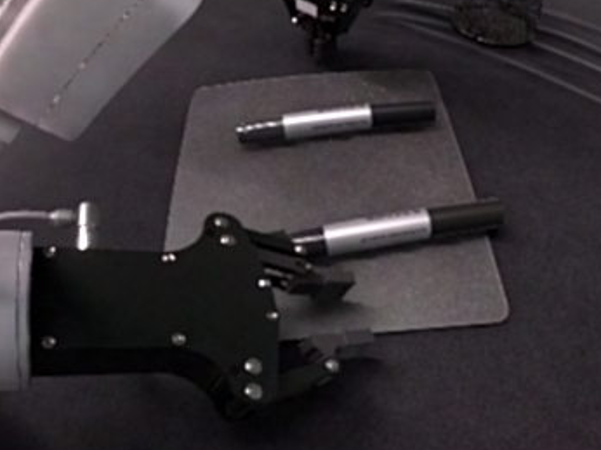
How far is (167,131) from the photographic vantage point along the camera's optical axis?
1.253ft

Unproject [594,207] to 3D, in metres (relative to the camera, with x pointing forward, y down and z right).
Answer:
(0.299, -0.019, 0.195)

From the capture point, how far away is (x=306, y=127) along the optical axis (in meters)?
0.341

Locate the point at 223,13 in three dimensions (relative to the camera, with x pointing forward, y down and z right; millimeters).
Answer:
(502, -225, -86)

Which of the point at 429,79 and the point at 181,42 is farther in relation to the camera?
the point at 181,42

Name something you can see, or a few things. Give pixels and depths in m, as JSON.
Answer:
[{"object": "black mesh pen holder", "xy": [513, 40], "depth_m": 0.423}, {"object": "black silver marker", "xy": [405, 108], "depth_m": 0.339}]

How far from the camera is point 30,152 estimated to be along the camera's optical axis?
39.6 cm

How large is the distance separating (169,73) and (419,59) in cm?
21.7

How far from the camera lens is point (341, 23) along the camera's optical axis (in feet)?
1.177

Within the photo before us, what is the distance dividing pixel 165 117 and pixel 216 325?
250 millimetres

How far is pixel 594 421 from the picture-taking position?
0.210 m

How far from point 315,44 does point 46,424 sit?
0.333 metres

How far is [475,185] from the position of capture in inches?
12.49

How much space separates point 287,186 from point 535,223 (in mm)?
160

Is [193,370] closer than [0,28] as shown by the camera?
No

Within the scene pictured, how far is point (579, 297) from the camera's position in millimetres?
257

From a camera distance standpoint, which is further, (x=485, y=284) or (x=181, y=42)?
(x=181, y=42)

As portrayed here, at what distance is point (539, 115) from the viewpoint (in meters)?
0.361
